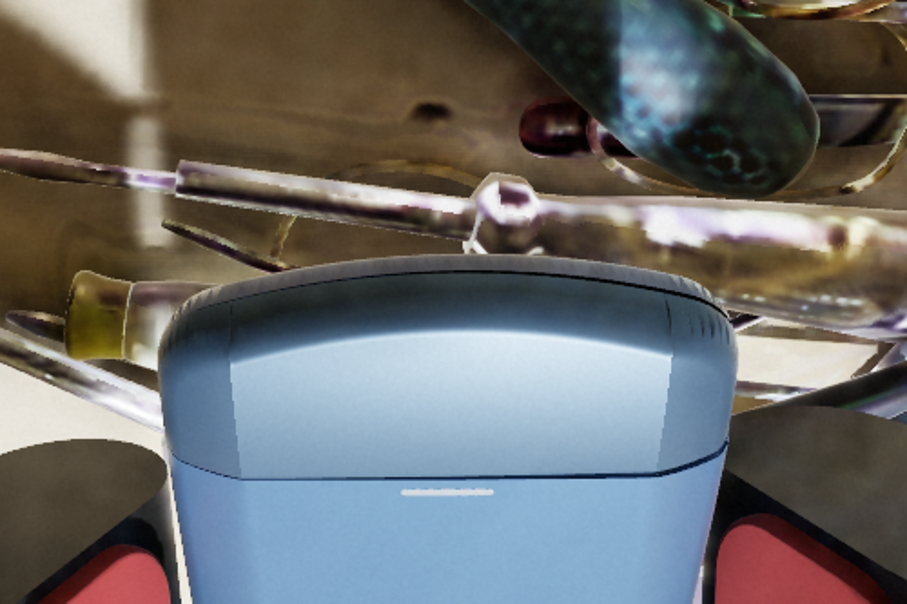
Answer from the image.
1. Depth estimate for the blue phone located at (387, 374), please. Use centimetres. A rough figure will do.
Approximately 13cm.
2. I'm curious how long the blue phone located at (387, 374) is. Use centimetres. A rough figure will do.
Roughly 6cm.
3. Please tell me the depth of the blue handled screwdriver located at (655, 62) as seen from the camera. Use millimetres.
178mm or so.
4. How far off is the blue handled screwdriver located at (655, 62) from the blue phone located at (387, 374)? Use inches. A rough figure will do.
I get 3in.
